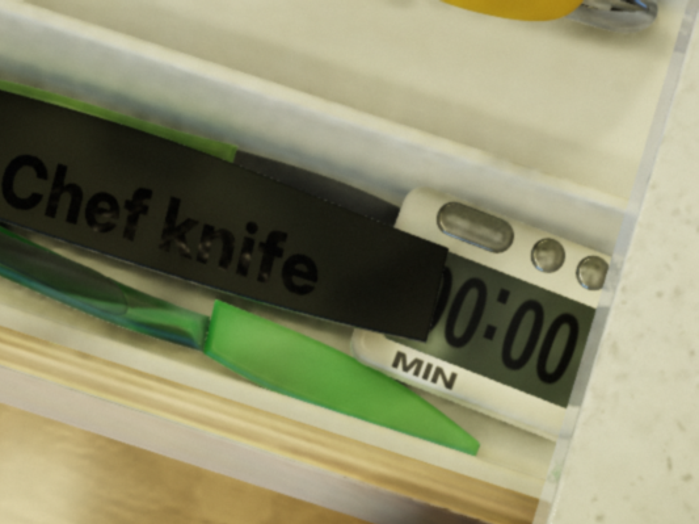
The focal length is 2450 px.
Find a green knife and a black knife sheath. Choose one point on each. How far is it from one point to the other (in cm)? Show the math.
Green knife: pixel (297, 363), depth ≈ 79.0 cm
Black knife sheath: pixel (324, 242), depth ≈ 78.6 cm
Offset in the image plane ≈ 4.0 cm
Depth offset = 79.0 − 78.6 = 0.4 cm
Straight-line distance = √(offset in the image plane² + depth offset²) = √(4.0² + 0.4²) = 4.0 cm
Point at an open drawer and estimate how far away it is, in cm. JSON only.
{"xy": [451, 494], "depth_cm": 70.5}
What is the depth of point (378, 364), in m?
0.785
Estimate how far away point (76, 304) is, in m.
0.790
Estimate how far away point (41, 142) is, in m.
0.796
